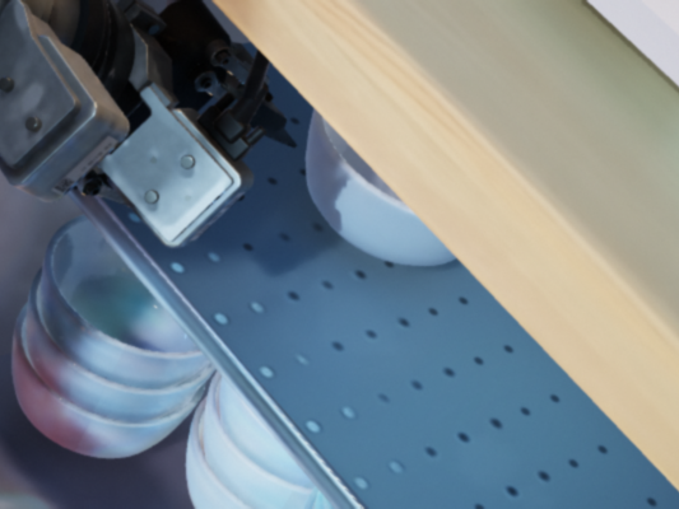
> Estimate the distance that separates pixel column 231, row 163 and pixel column 45, row 395. I need it in m.
approx. 0.35 m
> What's the camera depth reading for pixel column 315, row 157? I need it in m.
approx. 0.98 m
> Which sits in front relative to the camera, pixel column 45, row 395 or pixel column 231, row 163?
pixel column 231, row 163
